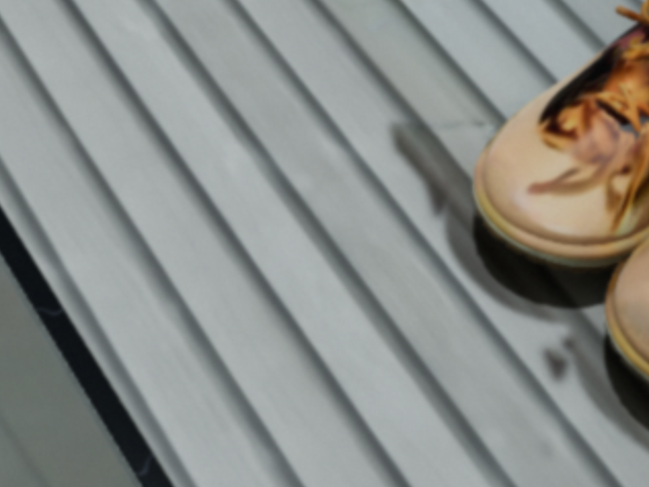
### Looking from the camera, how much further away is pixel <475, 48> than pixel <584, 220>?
12.6 cm.

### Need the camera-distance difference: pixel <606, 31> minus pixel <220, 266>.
11.9 cm.

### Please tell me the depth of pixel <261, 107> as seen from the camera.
79.7 cm.

